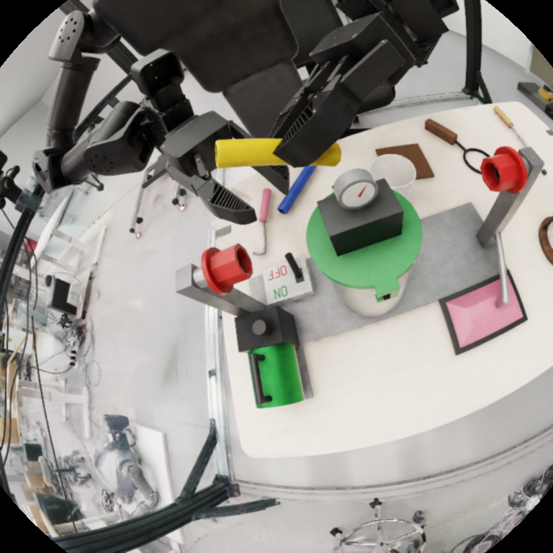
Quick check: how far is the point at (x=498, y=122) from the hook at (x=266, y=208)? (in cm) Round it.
66
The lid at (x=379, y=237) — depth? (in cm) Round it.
19
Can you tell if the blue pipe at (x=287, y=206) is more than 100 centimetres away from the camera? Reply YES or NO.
NO
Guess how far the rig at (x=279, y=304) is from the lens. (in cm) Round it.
40
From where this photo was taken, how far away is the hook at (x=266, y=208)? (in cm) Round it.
48
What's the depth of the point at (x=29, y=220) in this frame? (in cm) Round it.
40
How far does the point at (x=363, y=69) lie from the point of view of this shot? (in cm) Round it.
12
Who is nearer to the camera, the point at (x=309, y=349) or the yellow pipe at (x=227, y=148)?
yellow pipe at (x=227, y=148)
